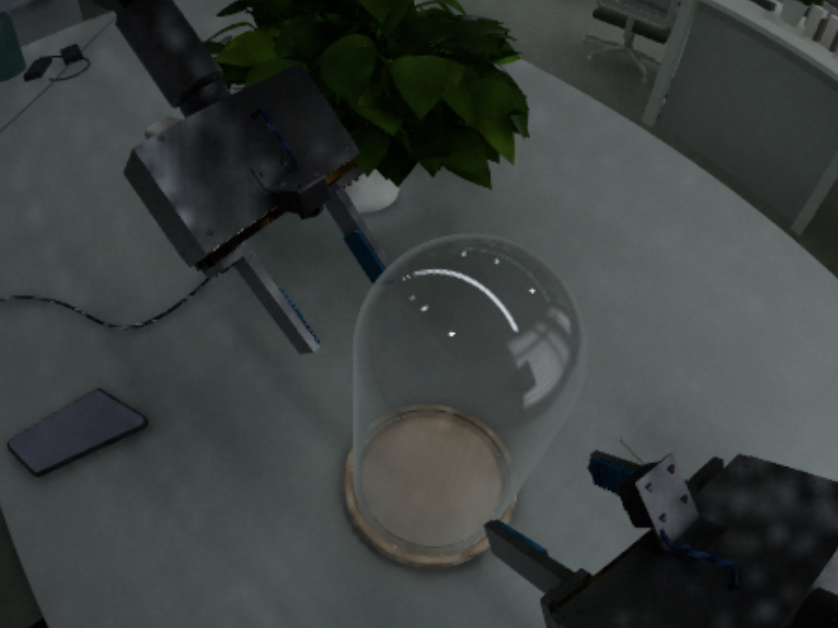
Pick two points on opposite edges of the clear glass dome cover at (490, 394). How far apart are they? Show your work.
Real span ≈ 13.4 cm
Edges: (353, 394), (579, 394)
Span in pixels = 579 - 353 = 226 px
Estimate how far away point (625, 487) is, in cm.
22.9
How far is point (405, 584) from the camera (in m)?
0.468
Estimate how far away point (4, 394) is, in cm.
56.2
